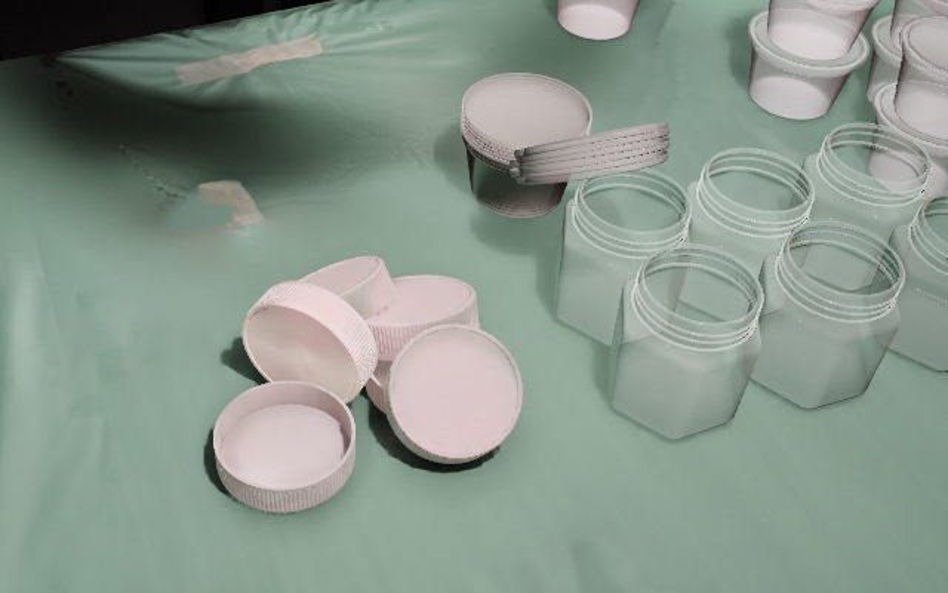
The width across the pale pink screw cap at (x=292, y=470) works out to 6 centimetres.
The depth of the pale pink screw cap at (x=292, y=470) is 45 centimetres.
